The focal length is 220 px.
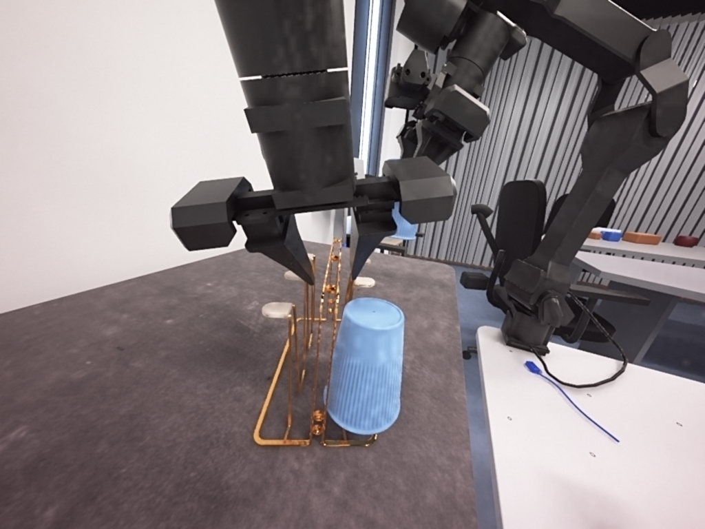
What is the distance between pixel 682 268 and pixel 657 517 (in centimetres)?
153.8

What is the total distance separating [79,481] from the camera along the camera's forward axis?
19.8 centimetres

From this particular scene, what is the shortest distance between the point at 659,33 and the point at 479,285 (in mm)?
1198

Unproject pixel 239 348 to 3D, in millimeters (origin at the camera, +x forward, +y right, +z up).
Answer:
(364, -185, -139)

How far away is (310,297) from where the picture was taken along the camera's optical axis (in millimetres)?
544

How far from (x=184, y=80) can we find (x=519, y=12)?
30.21 inches

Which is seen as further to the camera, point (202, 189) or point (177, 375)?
point (177, 375)

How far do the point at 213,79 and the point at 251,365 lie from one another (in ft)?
2.730

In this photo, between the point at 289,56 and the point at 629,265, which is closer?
the point at 289,56

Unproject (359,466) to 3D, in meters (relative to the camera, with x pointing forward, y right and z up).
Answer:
(0.222, 0.007, -0.203)

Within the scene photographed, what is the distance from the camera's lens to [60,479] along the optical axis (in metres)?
0.198

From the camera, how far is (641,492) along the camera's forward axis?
222mm

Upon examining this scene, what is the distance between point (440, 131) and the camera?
0.828ft

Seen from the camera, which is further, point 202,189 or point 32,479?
point 32,479

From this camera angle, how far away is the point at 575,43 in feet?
0.906

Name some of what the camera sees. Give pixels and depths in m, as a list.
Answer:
- blue cup [369, 360]: 0.194 m
- gold cup rack [271, 312]: 0.208 m

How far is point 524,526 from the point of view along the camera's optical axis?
0.635 ft

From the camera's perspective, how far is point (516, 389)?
331 millimetres
